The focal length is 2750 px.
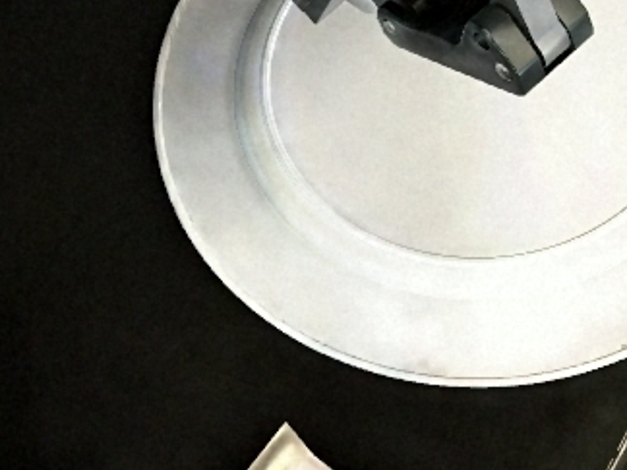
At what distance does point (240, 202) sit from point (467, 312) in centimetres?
7.4

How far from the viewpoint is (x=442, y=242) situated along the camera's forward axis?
30.21 inches

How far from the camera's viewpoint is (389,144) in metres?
0.78

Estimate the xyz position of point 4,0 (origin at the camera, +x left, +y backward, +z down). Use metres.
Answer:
(0.093, -0.832, -0.071)

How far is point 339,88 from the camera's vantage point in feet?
2.61

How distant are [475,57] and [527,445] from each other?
0.12m

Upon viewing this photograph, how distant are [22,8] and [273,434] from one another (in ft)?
0.53

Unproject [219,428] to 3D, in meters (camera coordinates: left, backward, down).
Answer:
(0.026, -0.758, 0.053)

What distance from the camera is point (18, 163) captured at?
31.62 inches

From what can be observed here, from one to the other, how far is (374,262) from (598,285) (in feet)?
0.21

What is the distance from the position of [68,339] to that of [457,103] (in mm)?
130

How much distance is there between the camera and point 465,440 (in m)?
0.75

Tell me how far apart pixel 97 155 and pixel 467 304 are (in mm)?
121

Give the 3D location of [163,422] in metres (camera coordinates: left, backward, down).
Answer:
(0.041, -0.760, 0.052)

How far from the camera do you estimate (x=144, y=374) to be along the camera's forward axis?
767 mm

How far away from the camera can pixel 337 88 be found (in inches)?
31.30

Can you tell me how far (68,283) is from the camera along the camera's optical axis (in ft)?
2.57

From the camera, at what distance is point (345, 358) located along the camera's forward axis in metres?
0.76
